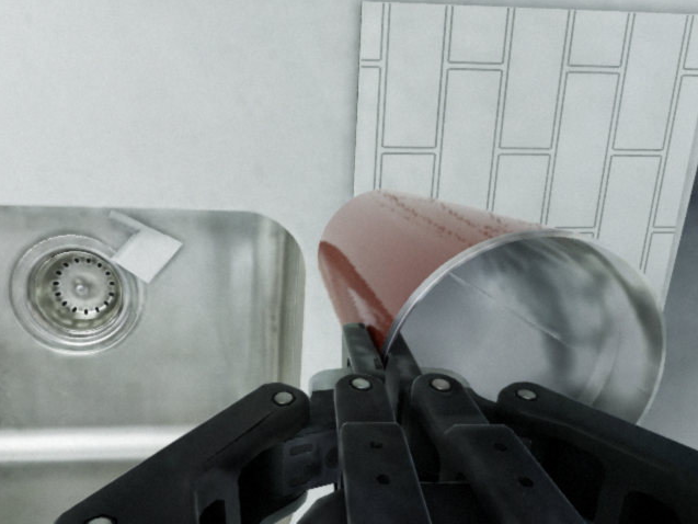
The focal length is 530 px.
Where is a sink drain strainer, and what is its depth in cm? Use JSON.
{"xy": [80, 296], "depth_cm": 51.7}
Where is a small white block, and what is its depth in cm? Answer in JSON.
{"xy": [152, 255], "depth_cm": 47.5}
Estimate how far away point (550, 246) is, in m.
0.18
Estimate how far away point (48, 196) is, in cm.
31.3
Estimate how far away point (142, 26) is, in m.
0.29
